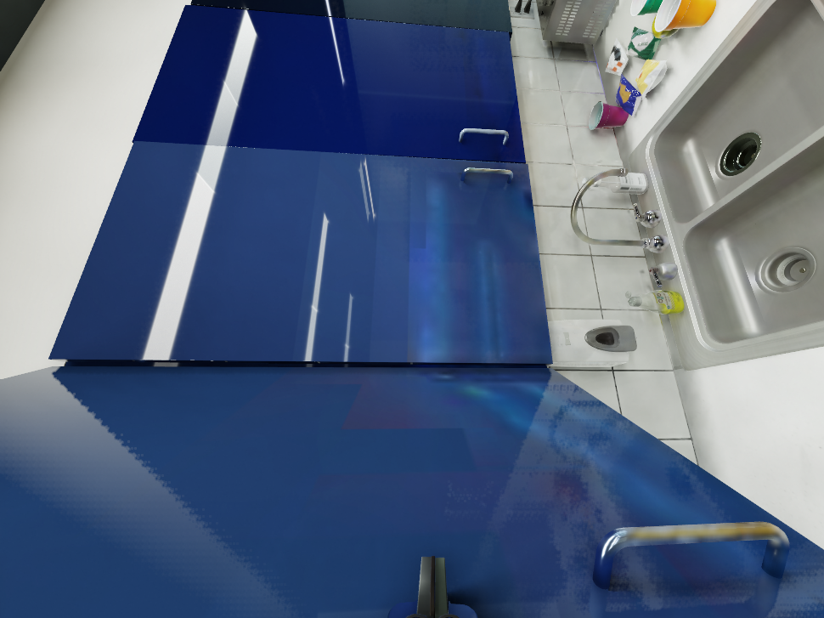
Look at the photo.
the point at (x=572, y=422) vs the point at (x=590, y=542) nearest fingers ... The point at (x=590, y=542)
the point at (x=324, y=499) sideways correction ... Left 7.8 cm
wrist frame vert delta from the tool axis to the point at (x=324, y=499) ... Up 1.0 cm
